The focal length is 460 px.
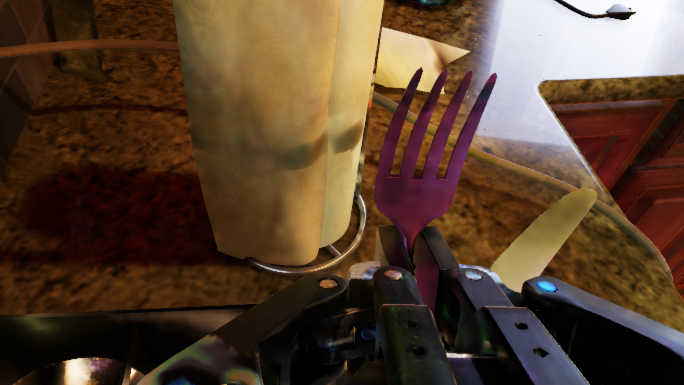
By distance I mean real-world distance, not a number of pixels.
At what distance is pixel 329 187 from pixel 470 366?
0.272 m

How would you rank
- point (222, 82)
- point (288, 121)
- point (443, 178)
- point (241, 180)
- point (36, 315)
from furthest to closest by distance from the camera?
point (241, 180) → point (288, 121) → point (222, 82) → point (36, 315) → point (443, 178)

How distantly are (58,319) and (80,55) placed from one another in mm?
465

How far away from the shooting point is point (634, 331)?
0.349 ft

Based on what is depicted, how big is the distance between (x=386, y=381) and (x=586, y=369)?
64mm

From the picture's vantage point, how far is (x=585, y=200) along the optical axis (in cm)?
18.4

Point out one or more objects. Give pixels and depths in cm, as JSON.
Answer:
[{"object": "pale yellow utensil", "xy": [562, 217], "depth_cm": 18.9}, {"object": "power cord", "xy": [556, 184], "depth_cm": 45.1}]

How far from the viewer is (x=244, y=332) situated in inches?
3.92

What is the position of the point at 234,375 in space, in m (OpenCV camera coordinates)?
(-0.020, 0.034, 0.086)

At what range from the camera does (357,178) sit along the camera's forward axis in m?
0.433

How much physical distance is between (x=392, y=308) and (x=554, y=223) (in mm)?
116

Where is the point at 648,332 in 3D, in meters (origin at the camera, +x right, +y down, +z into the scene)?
(0.070, 0.032, 0.106)

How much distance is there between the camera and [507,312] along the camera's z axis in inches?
4.12

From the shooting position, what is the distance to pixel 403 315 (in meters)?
0.102

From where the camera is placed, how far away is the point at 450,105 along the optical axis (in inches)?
5.09

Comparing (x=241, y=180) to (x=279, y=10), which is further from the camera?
(x=241, y=180)

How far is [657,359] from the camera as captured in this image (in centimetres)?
10.3

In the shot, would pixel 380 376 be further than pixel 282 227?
No
